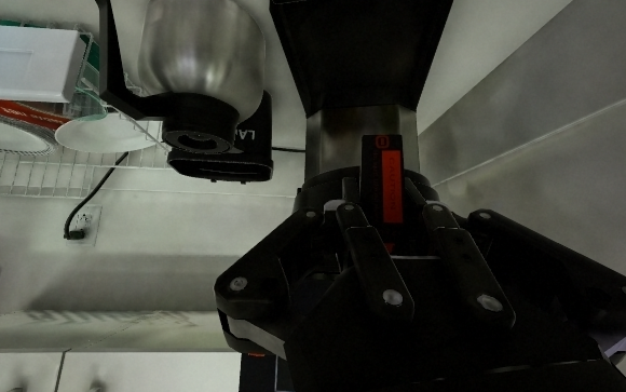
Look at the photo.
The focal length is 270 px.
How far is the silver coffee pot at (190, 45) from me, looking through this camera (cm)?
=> 30.0
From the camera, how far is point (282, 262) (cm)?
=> 10.1
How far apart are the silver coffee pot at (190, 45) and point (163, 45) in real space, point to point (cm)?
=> 3.1
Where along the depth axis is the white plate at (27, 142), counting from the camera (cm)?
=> 65.2
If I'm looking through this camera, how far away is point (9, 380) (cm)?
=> 39.2
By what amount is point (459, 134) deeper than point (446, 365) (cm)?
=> 48.4
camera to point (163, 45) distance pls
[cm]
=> 30.0
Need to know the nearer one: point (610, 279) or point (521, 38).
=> point (610, 279)
